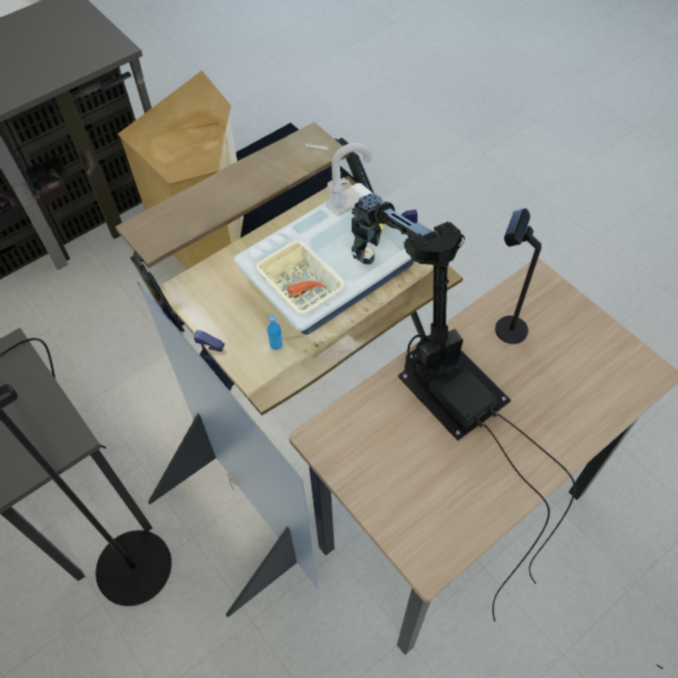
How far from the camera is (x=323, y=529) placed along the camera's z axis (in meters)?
1.97

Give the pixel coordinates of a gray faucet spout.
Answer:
[361, 147]

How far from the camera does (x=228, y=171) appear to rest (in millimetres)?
1876

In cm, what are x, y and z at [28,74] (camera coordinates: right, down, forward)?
(-96.8, -82.3, 229.1)

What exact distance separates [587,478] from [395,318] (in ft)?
2.73

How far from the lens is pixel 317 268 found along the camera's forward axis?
1715mm

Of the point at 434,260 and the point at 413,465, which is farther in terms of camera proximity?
the point at 413,465

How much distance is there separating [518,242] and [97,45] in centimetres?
165.4

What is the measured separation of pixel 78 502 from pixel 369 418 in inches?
27.62

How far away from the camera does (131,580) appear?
2118 mm

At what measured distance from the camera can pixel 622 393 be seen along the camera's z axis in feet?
5.33

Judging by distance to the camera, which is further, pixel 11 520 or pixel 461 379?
pixel 11 520

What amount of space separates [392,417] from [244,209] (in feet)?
2.08

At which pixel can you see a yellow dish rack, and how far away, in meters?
(288, 253), 1.732 meters

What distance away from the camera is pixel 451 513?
4.863ft

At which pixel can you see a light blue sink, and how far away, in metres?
(321, 241), 1.780 metres

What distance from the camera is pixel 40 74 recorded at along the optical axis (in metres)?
2.29

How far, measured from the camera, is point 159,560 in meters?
2.15

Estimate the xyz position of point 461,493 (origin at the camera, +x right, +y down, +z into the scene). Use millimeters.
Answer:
(250, 315, 1505)

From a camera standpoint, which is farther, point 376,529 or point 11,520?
point 11,520
